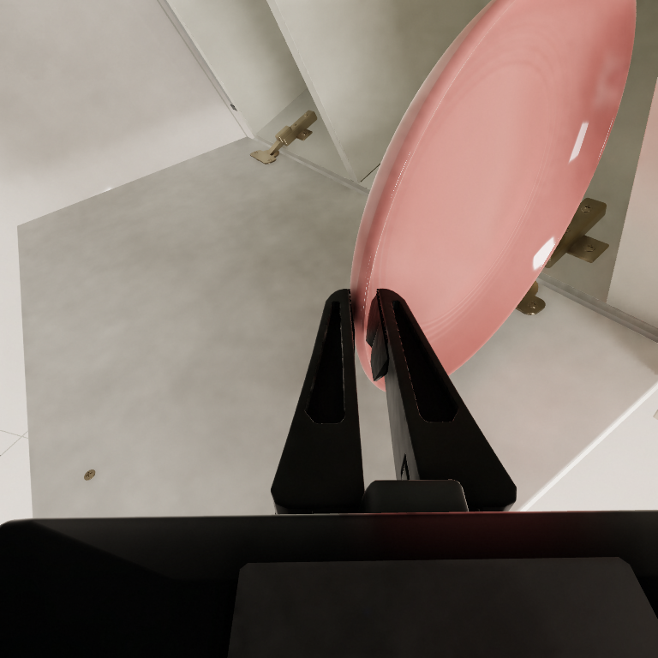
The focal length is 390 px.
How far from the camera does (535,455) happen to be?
212mm

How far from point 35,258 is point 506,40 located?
0.549 metres

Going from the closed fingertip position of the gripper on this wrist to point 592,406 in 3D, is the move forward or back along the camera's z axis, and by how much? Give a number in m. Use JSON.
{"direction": "forward", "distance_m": 0.098}

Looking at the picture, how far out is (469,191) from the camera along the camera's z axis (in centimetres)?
15.8

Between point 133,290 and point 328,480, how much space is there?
0.383 metres

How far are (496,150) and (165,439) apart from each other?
0.825 ft

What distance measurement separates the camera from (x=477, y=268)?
20.6cm

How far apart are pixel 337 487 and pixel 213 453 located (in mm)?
199

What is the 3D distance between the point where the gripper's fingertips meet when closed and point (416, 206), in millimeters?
43

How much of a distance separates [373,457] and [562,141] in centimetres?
19.3

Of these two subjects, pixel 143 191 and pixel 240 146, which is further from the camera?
pixel 240 146

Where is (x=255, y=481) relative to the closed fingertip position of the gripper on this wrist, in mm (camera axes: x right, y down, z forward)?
(-53, 99, 100)

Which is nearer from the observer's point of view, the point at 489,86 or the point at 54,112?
the point at 489,86

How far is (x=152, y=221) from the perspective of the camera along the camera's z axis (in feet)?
1.627

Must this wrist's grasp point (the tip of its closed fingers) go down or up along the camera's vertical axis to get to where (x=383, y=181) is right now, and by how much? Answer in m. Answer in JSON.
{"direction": "up", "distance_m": 0.030}

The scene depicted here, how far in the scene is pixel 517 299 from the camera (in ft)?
0.760

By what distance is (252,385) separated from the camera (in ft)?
0.915

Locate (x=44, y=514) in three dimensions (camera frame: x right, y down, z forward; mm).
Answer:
(-173, 113, 235)

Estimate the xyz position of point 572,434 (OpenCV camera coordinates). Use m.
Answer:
(0.136, 0.059, 0.216)

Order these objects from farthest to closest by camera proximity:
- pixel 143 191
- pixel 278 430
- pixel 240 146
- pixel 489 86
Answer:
pixel 240 146
pixel 143 191
pixel 278 430
pixel 489 86

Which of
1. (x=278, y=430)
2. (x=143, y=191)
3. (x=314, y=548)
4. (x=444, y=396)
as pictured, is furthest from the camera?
(x=143, y=191)

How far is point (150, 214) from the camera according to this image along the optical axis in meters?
0.512

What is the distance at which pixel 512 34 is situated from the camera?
12.5 centimetres

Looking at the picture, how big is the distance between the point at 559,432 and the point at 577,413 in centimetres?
1.8

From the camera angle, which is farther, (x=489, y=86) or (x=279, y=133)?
(x=279, y=133)

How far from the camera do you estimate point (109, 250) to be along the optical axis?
1.509ft

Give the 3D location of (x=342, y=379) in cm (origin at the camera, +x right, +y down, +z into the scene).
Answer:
(0.3, 1.3, 9.5)
